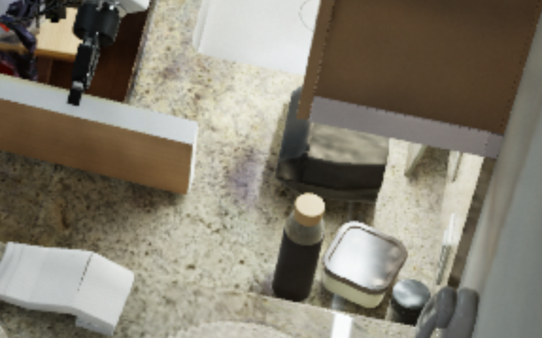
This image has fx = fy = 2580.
What's the distance to the dark bottle near (x=295, y=261) from the camera position? Round it. Tell me briefly.
Seen from the camera, the dark bottle near (x=295, y=261) lies at a depth of 4.4 m.

How far away from the viewer does the shallow cardboard box near (x=95, y=148) sit? Round it. Tell me briefly.
The camera is separated from the shallow cardboard box near (x=95, y=148) by 4.5 m.

What depth does the camera see point (x=527, y=172) at? Round it. Tell me briefly.
The range from the camera to point (x=527, y=172) is 3.5 m.

